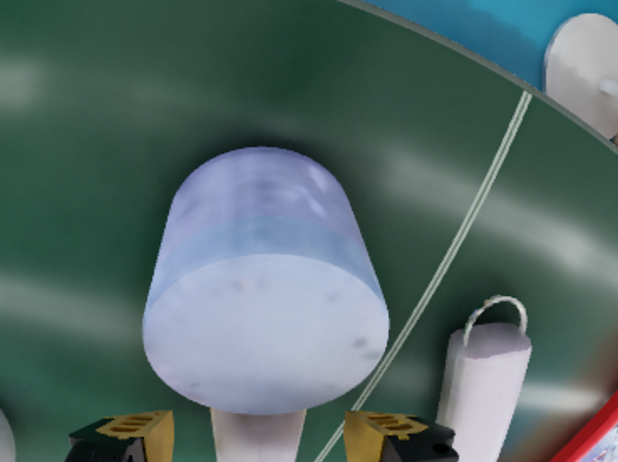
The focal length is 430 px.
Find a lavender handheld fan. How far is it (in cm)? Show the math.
Location: (303, 328)
Endpoints: (145, 349), (373, 266)
Size in the image = √((373 − 145)² + (349 − 266)²) = 243 px
True size ≈ 5.9 cm
Distance from the camera = focal length × true size / size in the image = 430 × 5.9 / 243 = 10.4 cm
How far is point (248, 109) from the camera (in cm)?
12.6
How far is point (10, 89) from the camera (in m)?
0.118
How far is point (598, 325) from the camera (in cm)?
18.1
